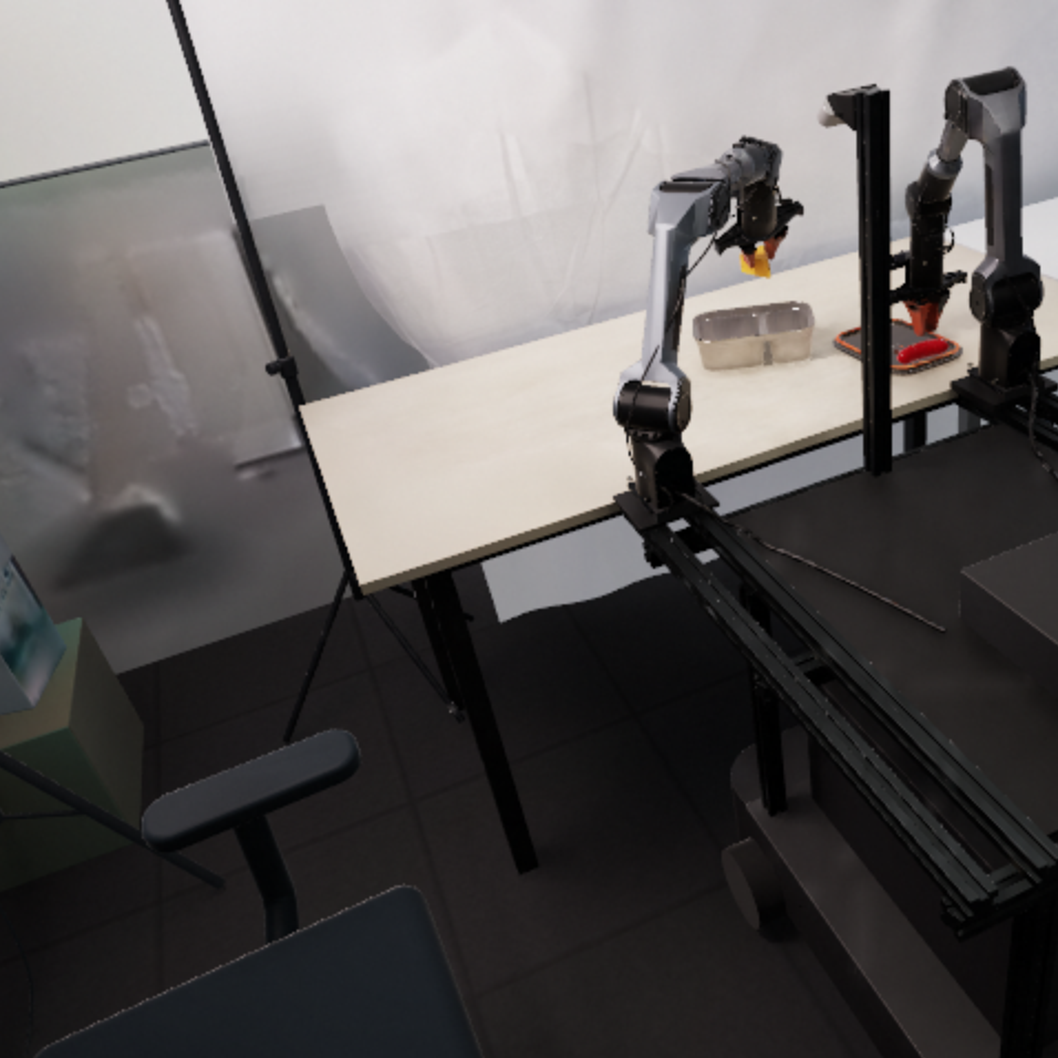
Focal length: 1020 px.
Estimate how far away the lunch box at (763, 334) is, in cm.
178.3
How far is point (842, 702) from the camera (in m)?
1.41
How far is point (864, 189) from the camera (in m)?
1.29
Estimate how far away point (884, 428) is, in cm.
146.5
